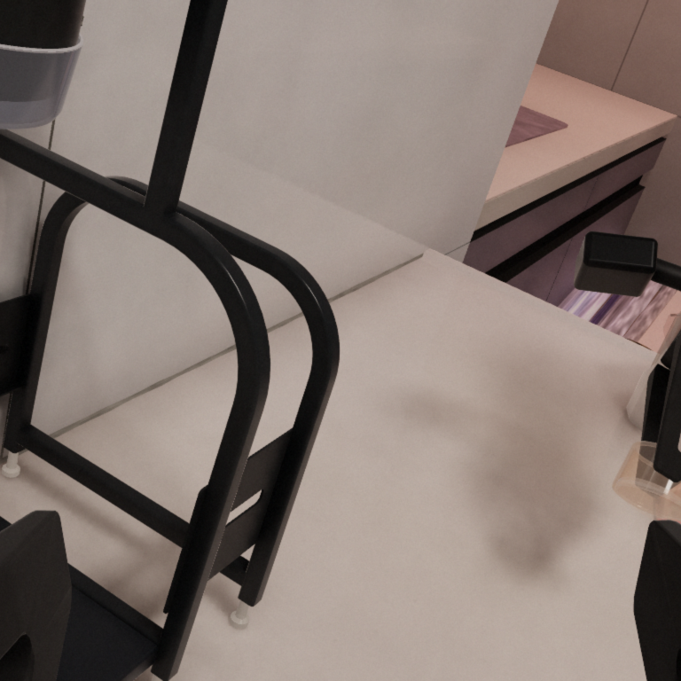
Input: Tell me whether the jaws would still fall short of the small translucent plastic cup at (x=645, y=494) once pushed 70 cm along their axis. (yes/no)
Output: no
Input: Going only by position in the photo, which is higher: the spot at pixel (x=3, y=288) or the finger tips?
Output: In the photo, the spot at pixel (x=3, y=288) appears higher than the finger tips.
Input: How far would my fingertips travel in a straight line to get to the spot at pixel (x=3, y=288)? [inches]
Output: Distance is 17.1 in.
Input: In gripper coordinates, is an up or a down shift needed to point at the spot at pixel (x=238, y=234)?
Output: In the gripper's frame, pointing straight at the spot at pixel (x=238, y=234) requires the gripper to move down.
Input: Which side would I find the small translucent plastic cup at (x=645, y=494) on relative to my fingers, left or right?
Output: It's right for the small translucent plastic cup at (x=645, y=494).
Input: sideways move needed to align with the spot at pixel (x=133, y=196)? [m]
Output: My estimate is 0.087 m left.
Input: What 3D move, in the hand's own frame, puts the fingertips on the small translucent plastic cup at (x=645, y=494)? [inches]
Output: Using the gripper's own axes, the move from the fingertips to the small translucent plastic cup at (x=645, y=494) is 6.4 in right, 9.6 in down and 12.9 in forward.
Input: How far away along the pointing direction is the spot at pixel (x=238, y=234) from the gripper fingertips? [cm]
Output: 32.6 cm or so.
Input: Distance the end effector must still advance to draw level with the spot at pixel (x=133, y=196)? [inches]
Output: Approximately 10.8 in.
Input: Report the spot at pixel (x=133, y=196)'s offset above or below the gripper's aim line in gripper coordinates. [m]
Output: The gripper's vertical error to the spot at pixel (x=133, y=196), expressed in its own frame, is 0.056 m down.
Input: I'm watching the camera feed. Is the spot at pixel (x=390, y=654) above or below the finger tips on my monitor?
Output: In the photo, the spot at pixel (x=390, y=654) is below the finger tips.
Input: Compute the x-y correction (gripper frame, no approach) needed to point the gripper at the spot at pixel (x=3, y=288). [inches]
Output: To center the spot at pixel (x=3, y=288) on the tool axis, the gripper moves 7.2 in left and 5.6 in down.
